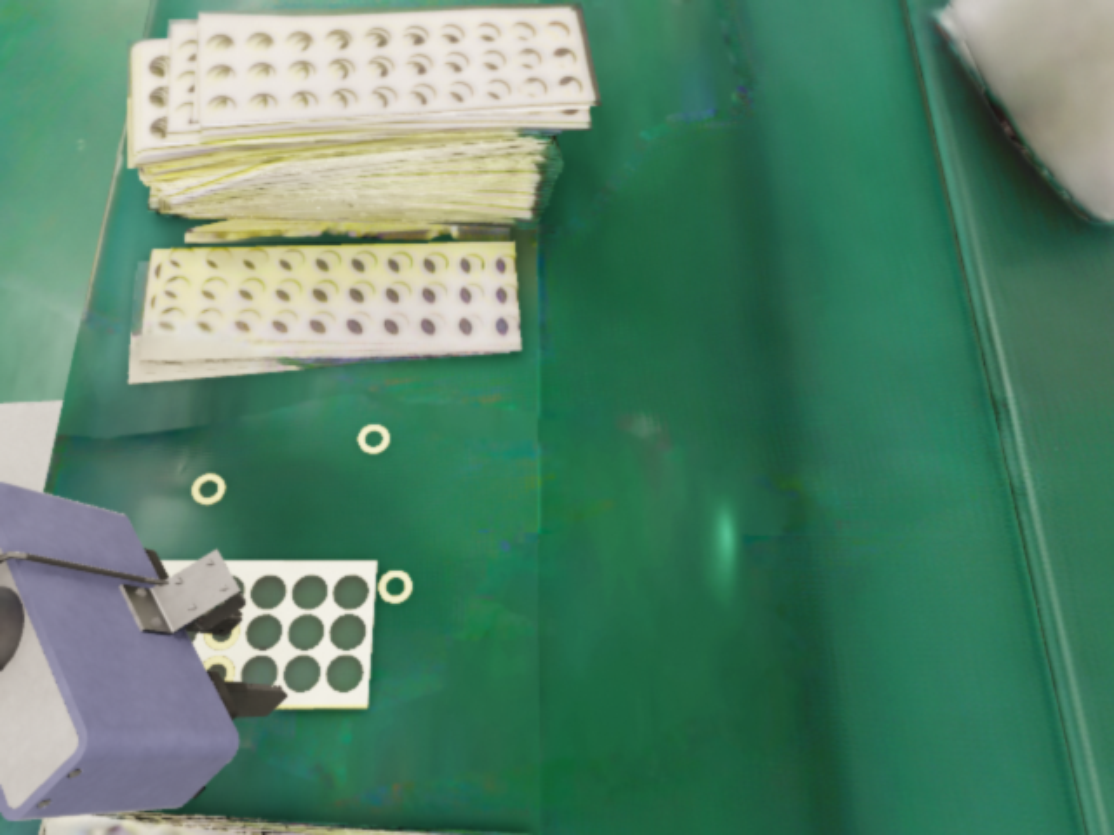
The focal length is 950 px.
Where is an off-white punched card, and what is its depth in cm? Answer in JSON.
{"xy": [321, 300], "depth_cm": 75.9}
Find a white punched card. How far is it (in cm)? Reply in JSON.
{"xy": [554, 65], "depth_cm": 71.8}
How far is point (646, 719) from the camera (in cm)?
65.5
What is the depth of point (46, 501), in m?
0.437
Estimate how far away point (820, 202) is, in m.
0.845
